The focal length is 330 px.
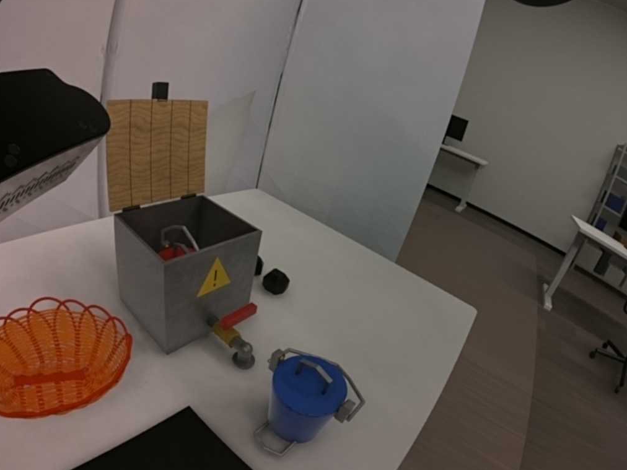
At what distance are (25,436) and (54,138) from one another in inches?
10.89

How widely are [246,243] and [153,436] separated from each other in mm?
218

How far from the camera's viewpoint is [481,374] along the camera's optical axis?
4.683ft

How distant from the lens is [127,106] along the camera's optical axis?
0.288m

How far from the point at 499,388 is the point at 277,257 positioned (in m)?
1.468

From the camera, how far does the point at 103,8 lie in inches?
13.53

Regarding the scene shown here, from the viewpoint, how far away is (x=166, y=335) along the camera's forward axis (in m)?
0.303

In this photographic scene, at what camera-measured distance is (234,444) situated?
0.814 ft

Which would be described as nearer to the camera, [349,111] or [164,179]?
[164,179]

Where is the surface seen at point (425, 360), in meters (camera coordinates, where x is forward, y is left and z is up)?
(0.410, -0.154, -0.171)

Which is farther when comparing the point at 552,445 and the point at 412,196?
the point at 552,445

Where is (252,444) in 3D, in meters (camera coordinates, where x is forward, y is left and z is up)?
(0.254, 0.055, -0.190)

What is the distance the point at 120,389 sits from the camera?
25.8 centimetres

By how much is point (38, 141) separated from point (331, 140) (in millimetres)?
698

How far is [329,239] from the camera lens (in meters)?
0.670

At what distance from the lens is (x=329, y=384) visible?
0.245 metres

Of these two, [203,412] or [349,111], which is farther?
[349,111]
